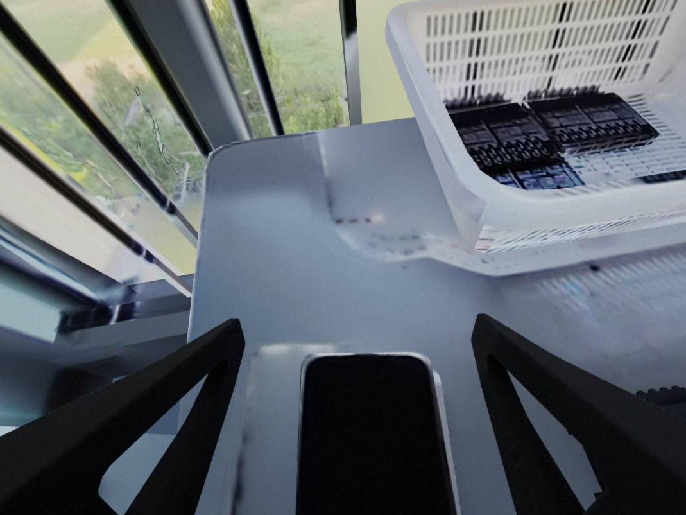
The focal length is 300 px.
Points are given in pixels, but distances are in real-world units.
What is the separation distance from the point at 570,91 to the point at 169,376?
0.515 meters

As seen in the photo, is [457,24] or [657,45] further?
[657,45]

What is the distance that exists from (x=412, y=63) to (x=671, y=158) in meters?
0.332

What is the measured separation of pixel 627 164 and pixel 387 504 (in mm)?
418

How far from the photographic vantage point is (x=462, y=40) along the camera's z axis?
32.6cm

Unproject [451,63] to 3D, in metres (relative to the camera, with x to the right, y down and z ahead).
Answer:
(0.130, -0.225, 0.340)

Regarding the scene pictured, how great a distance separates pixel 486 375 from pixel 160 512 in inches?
4.05

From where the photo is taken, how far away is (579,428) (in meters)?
0.056

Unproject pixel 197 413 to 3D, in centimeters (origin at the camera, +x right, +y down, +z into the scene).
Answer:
(-4.5, 5.0, 9.8)

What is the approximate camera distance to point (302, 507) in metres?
0.145

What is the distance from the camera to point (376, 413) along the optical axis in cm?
16.3

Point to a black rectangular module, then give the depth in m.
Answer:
(609, 111), 0.345 m

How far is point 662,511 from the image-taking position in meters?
0.040

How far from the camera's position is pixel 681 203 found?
155 millimetres

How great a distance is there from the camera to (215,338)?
9.8cm

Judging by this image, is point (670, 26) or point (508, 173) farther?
point (670, 26)

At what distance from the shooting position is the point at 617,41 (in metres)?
0.337

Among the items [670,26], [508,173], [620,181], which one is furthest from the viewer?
[670,26]
